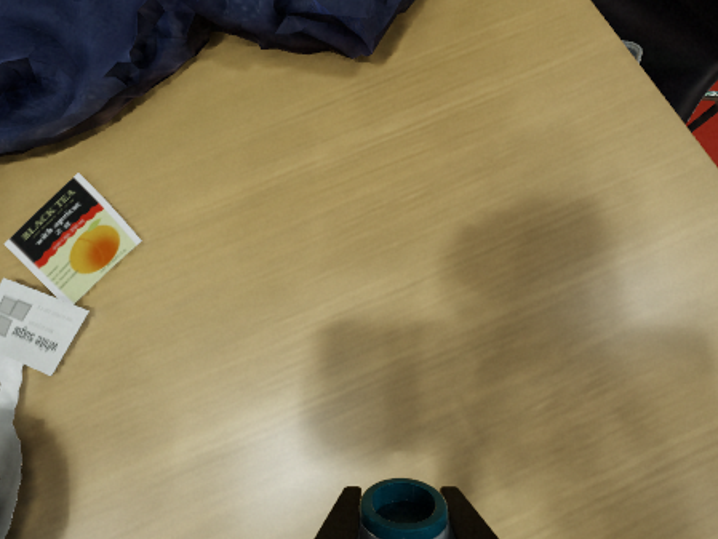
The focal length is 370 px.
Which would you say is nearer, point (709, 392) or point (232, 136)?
point (709, 392)

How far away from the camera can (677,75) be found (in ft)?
1.667

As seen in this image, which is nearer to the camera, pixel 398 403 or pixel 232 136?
pixel 398 403

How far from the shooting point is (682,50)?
1.638ft

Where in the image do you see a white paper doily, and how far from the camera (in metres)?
(2, 419), 0.209 metres

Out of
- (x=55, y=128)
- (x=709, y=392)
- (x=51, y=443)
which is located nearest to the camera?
(x=709, y=392)

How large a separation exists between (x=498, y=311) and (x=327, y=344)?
0.094 metres

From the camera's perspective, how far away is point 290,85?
0.786 feet

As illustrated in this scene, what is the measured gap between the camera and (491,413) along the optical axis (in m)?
0.187

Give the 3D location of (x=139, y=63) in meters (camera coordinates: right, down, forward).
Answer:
(-0.137, -0.130, 0.236)

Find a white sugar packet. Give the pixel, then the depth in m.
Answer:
(16,322), 0.216 m

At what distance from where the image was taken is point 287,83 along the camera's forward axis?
9.45 inches

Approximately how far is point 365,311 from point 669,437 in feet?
0.532

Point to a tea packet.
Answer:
(55, 255)

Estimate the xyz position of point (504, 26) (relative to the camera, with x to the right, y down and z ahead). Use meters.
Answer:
(0.096, -0.160, 0.235)

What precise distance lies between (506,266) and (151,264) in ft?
0.665

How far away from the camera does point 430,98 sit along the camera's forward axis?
0.228m

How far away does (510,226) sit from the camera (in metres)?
0.207

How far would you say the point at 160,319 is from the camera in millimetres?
214

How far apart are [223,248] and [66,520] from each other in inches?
6.08
